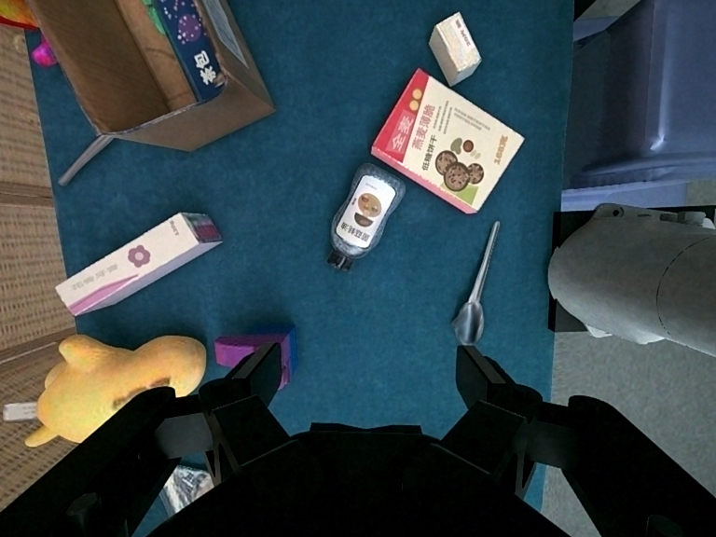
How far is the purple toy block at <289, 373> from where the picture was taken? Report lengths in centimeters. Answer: 40.3 centimeters from the camera.
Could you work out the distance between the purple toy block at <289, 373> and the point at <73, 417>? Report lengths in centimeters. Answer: That's roughly 24.9 centimeters.
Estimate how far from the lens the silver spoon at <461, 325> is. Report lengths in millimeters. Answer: Around 429 millimeters.
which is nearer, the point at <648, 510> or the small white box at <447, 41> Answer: The point at <648, 510>, it seems.
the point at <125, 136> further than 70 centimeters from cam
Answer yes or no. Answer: No.
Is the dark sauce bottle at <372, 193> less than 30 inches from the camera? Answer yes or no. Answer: Yes.
